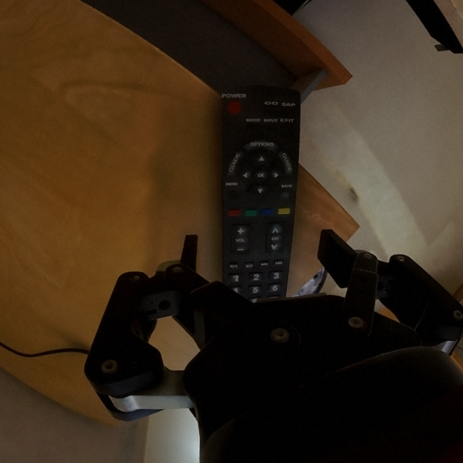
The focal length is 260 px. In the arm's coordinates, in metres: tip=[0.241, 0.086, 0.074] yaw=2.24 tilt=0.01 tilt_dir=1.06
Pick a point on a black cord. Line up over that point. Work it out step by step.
Black cord: pixel (81, 350)
Going straight down, the gripper lands at: (254, 228)
Error right in the picture ≈ -0.177 m
Error up in the picture ≈ -0.138 m
Picture right, in the arm's axes = (cos(yaw), sin(yaw)) = (cos(2.24), sin(2.24)) = (-0.620, 0.784)
Picture up, in the arm's axes = (-sin(yaw), cos(yaw)) = (-0.784, -0.620)
Move = error right × picture right + error up × picture up = -0.177 × (-0.620, 0.784) + (-0.138) × (-0.784, -0.620) = (0.218, -0.053) m
Target = tip + move = (0.241, 0.086) + (0.218, -0.053) = (0.459, 0.033) m
Distance to move = √(0.218² + (-0.053)²) = 0.224 m
Lined up already (within 0.02 m)? 0.224 ≥ 0.02, so no
